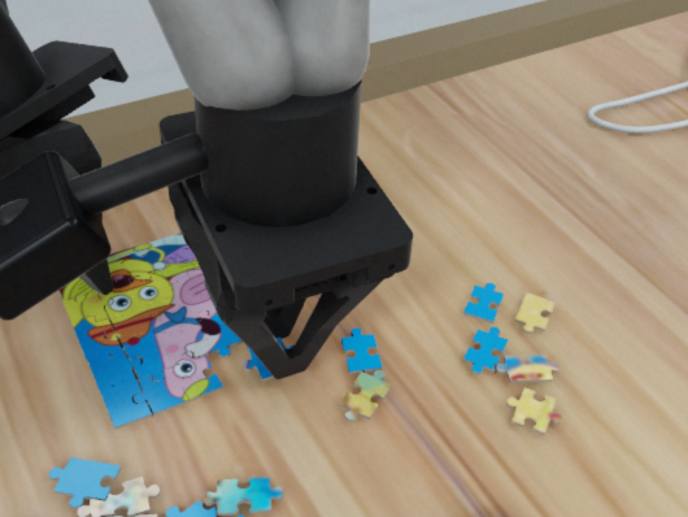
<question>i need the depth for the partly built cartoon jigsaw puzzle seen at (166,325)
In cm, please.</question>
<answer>Approximately 42.7 cm</answer>
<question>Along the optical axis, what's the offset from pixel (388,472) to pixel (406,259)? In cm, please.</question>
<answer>Approximately -5.4 cm</answer>
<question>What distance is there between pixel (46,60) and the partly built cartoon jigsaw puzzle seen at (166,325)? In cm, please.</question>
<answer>Approximately 12.8 cm</answer>
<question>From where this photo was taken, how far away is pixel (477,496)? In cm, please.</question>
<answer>Approximately 36.9 cm</answer>
